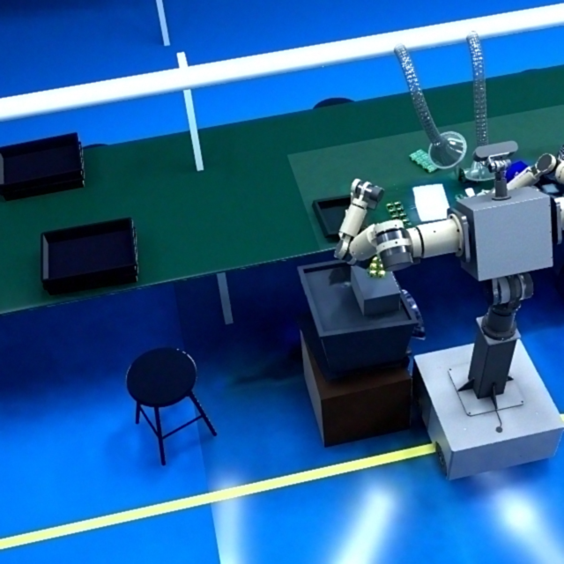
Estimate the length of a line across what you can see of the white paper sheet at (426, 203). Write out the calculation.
True span ≈ 14.5 cm
Edges: (416, 205), (446, 200)
Span in the image = sqrt((446 - 416)^2 + (205 - 200)^2) = 30 px
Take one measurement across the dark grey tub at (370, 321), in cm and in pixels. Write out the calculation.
True span ≈ 43.5 cm
Edges: (314, 324), (408, 294)
Span in the image = sqrt((408 - 314)^2 + (324 - 294)^2) = 99 px
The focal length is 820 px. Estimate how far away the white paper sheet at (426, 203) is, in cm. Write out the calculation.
Distance from the camera = focal length * true span / span in the image = 820 * 14.5 / 30 = 396.3 cm
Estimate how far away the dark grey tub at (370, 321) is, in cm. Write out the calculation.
Distance from the camera = focal length * true span / span in the image = 820 * 43.5 / 99 = 360.3 cm
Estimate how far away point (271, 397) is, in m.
3.945
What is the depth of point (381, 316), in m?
3.431
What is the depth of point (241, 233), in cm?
369.1
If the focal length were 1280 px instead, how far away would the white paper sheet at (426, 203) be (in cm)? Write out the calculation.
Distance from the camera = focal length * true span / span in the image = 1280 * 14.5 / 30 = 618.7 cm
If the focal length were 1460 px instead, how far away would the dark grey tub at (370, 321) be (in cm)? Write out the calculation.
Distance from the camera = focal length * true span / span in the image = 1460 * 43.5 / 99 = 641.5 cm
